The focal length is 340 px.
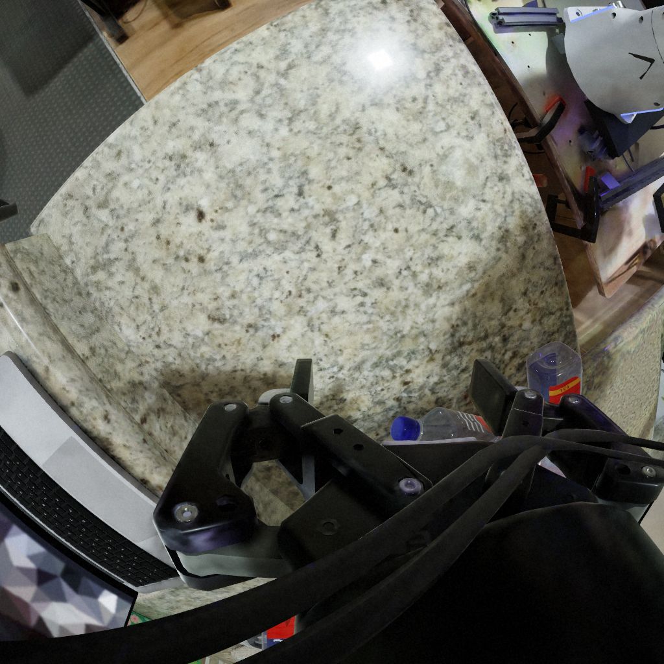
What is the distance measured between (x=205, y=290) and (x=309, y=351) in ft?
0.407

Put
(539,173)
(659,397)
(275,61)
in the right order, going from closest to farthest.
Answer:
(275,61) < (659,397) < (539,173)

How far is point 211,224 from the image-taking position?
296mm

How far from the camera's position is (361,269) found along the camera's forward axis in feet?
1.072

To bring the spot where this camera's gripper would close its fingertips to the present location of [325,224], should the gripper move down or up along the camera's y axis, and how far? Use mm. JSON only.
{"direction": "up", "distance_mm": 118}

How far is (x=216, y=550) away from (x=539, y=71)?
0.564m

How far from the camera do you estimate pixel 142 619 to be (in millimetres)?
391

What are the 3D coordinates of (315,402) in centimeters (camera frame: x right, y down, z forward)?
(-1.9, 7.9, 38.1)

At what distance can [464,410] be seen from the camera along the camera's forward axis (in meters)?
0.408

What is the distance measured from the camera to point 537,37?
0.943ft

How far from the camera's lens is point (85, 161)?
25.3 centimetres

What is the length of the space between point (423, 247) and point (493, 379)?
215 millimetres

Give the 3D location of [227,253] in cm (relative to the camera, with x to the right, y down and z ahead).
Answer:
(-9.9, -7.5, 30.9)

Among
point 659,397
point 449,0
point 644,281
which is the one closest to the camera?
point 449,0

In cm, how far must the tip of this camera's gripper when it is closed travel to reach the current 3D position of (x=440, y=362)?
22.6

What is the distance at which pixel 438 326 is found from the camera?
0.358 m

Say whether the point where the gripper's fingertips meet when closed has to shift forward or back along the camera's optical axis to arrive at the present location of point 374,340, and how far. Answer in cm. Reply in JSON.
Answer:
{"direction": "forward", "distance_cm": 18.6}

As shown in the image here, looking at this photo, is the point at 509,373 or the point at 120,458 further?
the point at 509,373

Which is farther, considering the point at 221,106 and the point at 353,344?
the point at 353,344

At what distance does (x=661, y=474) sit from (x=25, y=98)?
5.951 ft

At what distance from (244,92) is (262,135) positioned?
4.7 centimetres

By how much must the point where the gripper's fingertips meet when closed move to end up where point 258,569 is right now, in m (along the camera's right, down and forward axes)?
(-0.047, 0.035, -0.107)

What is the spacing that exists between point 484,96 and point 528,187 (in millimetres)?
108

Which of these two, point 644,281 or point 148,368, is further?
point 644,281

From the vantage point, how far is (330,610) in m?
0.038

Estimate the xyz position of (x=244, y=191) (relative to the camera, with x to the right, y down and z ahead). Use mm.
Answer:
(-80, -128, 288)

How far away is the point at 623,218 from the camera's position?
0.411 meters
